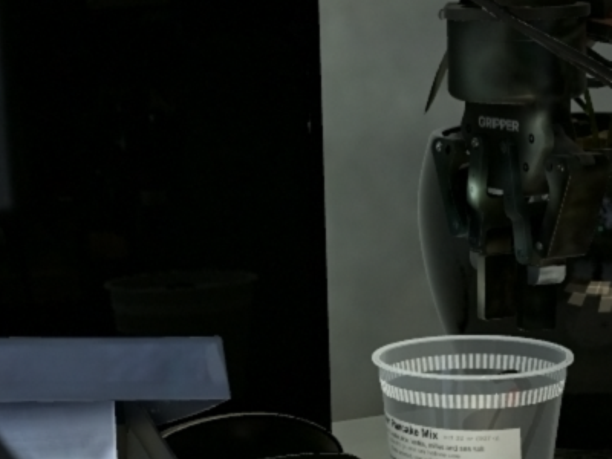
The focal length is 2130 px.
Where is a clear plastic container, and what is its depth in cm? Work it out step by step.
Pixel: (447, 401)
Opposite edges: (387, 426), (556, 426)
Size in pixels = 556 − 387 = 169 px
Physical size ≈ 9.6 cm
Depth = focal length × physical size / size in pixels = 2130 × 9.6 / 169 = 121.0 cm
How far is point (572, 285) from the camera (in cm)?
142.3
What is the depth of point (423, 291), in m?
1.76
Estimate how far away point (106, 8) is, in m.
1.33
